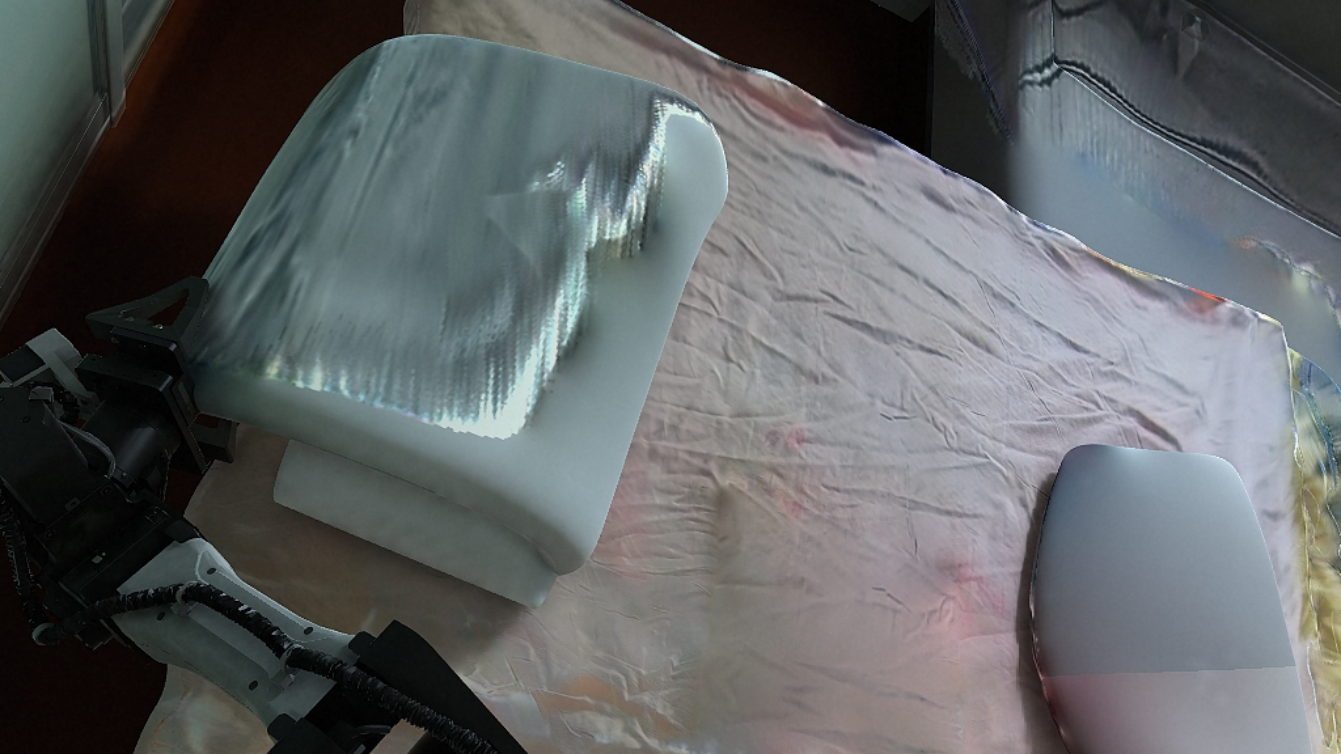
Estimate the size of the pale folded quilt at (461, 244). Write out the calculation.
Real size ~ 42.9 cm
Edges: (353, 534), (534, 51)
Apparent size = sqrt((534 - 353)**2 + (534 - 51)**2) = 516 px
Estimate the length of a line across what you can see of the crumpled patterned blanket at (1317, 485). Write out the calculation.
Real size ~ 26.0 cm
Edges: (1300, 392), (1333, 565)
Apparent size = sqrt((1333 - 1300)**2 + (565 - 392)**2) = 176 px
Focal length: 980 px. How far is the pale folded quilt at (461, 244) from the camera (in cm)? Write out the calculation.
Depth = focal length * real size / apparent size = 980 * 42.9 / 516 = 81.5 cm
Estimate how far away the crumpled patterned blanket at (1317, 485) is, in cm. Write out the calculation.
Depth = focal length * real size / apparent size = 980 * 26.0 / 176 = 144.8 cm
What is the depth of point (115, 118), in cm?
120.1
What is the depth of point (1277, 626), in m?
1.156
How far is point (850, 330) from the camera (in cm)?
110.4
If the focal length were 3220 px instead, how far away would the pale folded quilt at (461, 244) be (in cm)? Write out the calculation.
Depth = focal length * real size / apparent size = 3220 * 42.9 / 516 = 267.7 cm
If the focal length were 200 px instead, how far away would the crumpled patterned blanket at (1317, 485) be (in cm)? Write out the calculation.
Depth = focal length * real size / apparent size = 200 * 26.0 / 176 = 29.5 cm
